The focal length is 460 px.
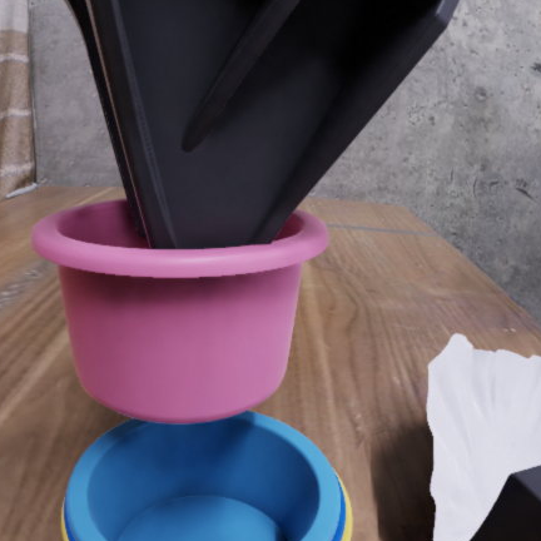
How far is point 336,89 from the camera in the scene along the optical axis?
0.083 meters

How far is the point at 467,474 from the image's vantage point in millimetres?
178

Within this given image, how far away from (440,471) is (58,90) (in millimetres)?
928

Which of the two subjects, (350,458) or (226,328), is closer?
(226,328)

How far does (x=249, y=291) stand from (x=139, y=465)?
0.291 ft

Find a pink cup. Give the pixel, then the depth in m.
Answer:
[198,356], 0.092 m

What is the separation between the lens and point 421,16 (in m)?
0.069

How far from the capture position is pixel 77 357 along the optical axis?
10.2cm

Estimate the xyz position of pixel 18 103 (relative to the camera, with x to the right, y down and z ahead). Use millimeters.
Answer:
(-476, -328, 752)

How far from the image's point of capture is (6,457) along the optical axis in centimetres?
18.0

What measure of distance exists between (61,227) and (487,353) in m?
0.238

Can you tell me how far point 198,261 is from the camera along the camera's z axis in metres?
0.079

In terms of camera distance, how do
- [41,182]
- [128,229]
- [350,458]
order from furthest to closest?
1. [41,182]
2. [350,458]
3. [128,229]

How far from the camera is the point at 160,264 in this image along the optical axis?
0.078m

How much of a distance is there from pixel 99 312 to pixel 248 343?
0.032 meters

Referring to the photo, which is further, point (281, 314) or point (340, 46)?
point (281, 314)

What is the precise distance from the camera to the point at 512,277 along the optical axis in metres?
0.933

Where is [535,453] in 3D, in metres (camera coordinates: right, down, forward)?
(0.149, 0.098, 0.212)
